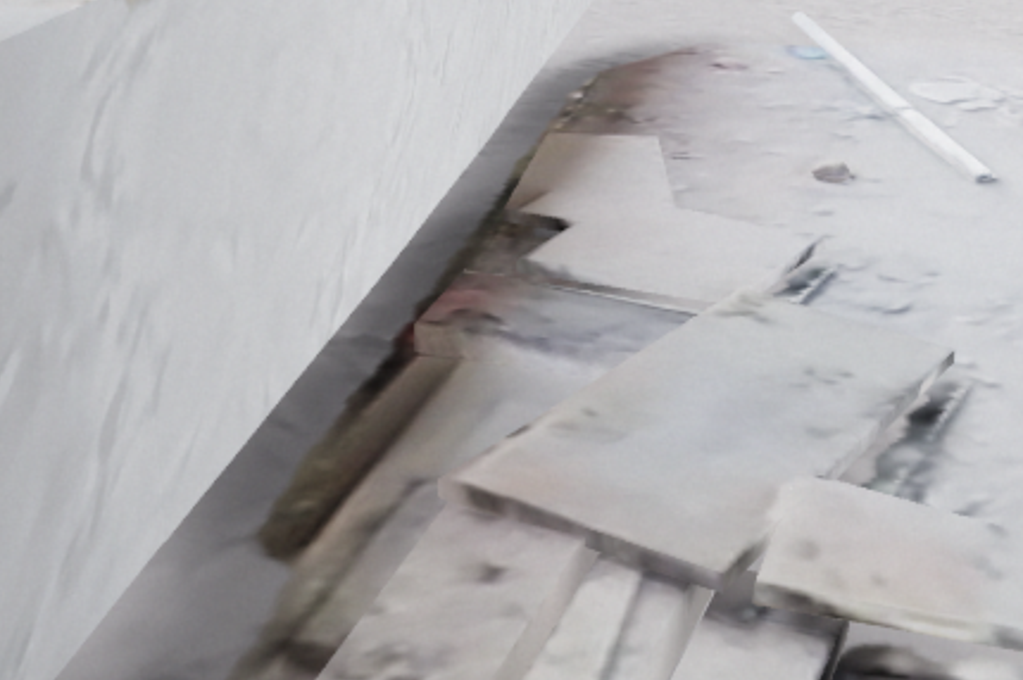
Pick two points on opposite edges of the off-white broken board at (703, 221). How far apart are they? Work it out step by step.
Real size ≈ 28.9 cm
Endpoints: (511, 192), (825, 240)
Apparent size = √((825 - 511)² + (240 - 192)²) = 318 px
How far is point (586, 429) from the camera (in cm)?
99.2
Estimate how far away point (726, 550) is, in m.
0.864
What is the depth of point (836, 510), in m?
0.925
